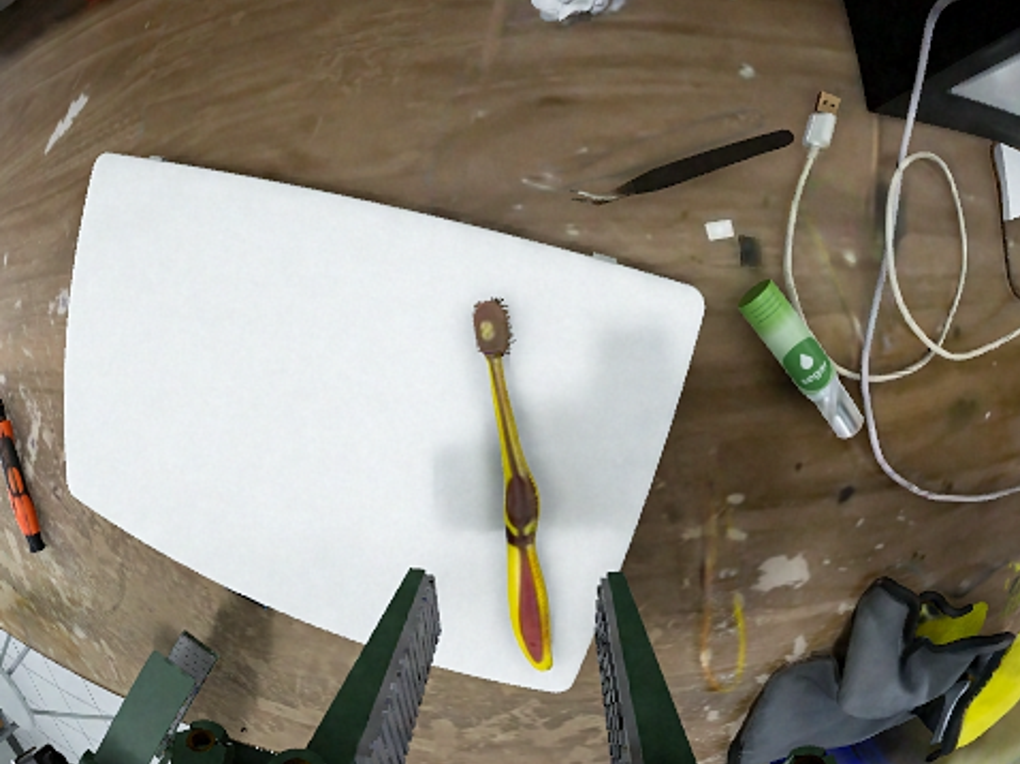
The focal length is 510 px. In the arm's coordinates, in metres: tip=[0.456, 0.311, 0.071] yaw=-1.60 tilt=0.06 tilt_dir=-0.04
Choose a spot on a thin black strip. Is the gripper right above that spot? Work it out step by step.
Thin black strip: at (671, 178)
Going straight down, the gripper lands at: (522, 541)
Error right in the image ≈ 0.062 m
Error up in the image ≈ 0.141 m
Image right, in the arm's axes = (cos(yaw), sin(yaw)) = (cos(-1.60), sin(-1.60)) = (-0.029, -1.000)
Image up, in the arm's axes = (-sin(yaw), cos(yaw)) = (1.000, -0.029)
Move = error right × image right + error up × image up = 0.062 × (-0.029, -1.000) + 0.141 × (1.000, -0.029) = (0.139, -0.066) m
New position = tip + move = (0.456, 0.311) + (0.139, -0.066) = (0.595, 0.245) m
Length of the move = √(0.139² + (-0.066)²) = 0.154 m
Lined up (within 0.02 m)? 0.154 ≥ 0.02, so no
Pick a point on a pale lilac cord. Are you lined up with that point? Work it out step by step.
Pale lilac cord: at (925, 48)
Going straight down, the gripper lands at: (522, 541)
Error right in the image ≈ 0.165 m
Error up in the image ≈ 0.197 m
Image right, in the arm's axes = (cos(yaw), sin(yaw)) = (cos(-1.60), sin(-1.60)) = (-0.029, -1.000)
Image up, in the arm's axes = (-sin(yaw), cos(yaw)) = (1.000, -0.029)
Move = error right × image right + error up × image up = 0.165 × (-0.029, -1.000) + 0.197 × (1.000, -0.029) = (0.192, -0.171) m
New position = tip + move = (0.456, 0.311) + (0.192, -0.171) = (0.648, 0.140) m
Length of the move = √(0.192² + (-0.171)²) = 0.257 m
Lined up (within 0.02 m)? 0.257 ≥ 0.02, so no
